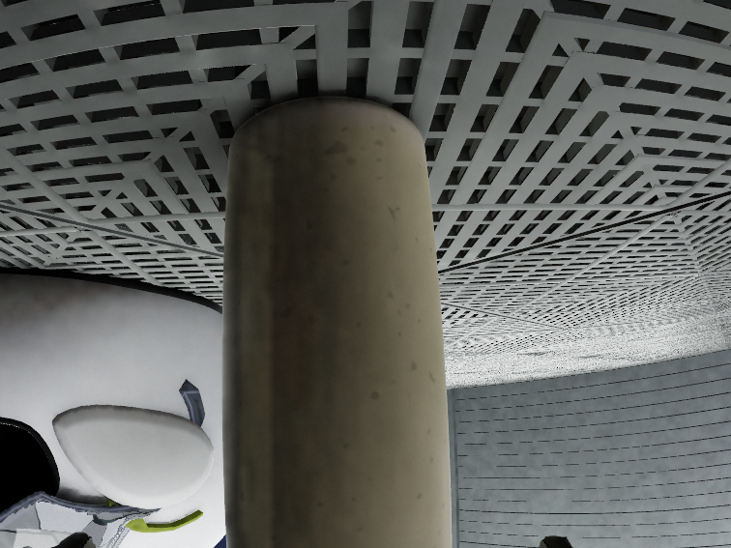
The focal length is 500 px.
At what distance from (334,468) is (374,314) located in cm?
3.5

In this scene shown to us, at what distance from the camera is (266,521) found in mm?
101

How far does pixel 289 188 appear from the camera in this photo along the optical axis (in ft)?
0.390

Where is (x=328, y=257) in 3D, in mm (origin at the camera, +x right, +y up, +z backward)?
(-8, 4, -113)

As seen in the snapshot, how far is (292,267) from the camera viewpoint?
0.373 feet

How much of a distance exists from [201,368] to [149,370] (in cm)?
4.3

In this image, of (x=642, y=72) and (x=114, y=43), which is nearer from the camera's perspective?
(x=114, y=43)

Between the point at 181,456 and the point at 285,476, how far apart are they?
20.9cm

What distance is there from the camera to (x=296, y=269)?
0.113 meters

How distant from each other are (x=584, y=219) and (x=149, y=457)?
27.2 centimetres

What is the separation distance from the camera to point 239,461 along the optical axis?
0.360 ft

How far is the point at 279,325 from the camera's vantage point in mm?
111

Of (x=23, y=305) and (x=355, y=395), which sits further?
(x=23, y=305)

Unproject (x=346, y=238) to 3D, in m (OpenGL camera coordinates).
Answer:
(-0.004, 0.008, -0.115)

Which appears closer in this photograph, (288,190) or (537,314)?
(288,190)

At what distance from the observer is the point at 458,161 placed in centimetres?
17.3

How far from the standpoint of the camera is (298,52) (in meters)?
0.112
